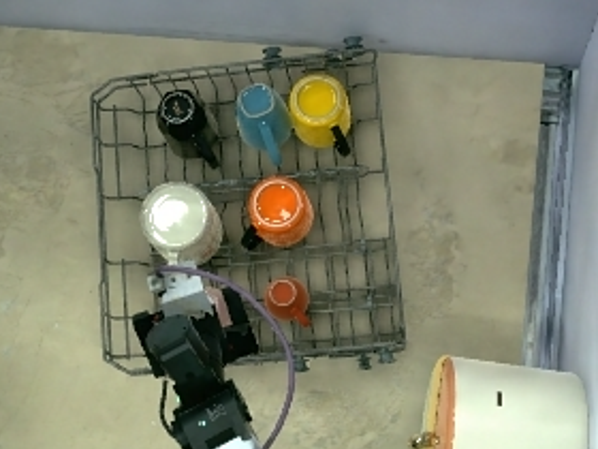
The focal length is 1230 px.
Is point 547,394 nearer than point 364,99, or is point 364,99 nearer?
point 547,394

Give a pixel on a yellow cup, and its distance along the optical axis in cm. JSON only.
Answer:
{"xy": [321, 116], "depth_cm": 179.0}

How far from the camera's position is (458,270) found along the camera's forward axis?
181.6 cm

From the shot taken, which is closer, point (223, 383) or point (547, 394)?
point (223, 383)

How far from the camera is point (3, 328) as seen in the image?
6.125 ft

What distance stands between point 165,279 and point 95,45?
0.604 m

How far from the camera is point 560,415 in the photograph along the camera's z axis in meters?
1.532

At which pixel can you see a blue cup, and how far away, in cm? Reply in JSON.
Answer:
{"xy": [265, 122], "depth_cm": 178.9}

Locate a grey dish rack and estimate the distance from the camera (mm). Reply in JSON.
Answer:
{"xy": [385, 353], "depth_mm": 1704}

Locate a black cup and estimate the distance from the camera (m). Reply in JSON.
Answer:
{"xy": [180, 112], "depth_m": 1.785}

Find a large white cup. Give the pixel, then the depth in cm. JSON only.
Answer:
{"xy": [195, 236], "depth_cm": 174.1}

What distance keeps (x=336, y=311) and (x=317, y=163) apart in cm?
22.8

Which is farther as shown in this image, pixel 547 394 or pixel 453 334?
pixel 453 334

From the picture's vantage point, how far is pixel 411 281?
71.63 inches

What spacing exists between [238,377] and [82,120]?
47.7 cm

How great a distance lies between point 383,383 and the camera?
179.0 cm

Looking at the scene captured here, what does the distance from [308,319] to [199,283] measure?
36.9cm

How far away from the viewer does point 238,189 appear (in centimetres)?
186.7

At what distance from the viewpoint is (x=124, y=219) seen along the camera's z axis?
6.187 ft

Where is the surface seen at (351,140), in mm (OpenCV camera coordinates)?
(80, -129, 1877)

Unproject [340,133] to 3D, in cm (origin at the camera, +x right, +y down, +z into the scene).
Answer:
(6.1, -13.3, 179.9)

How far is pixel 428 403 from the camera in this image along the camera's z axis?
169.3cm

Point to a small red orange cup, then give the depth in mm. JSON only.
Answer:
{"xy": [282, 291], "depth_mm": 1766}
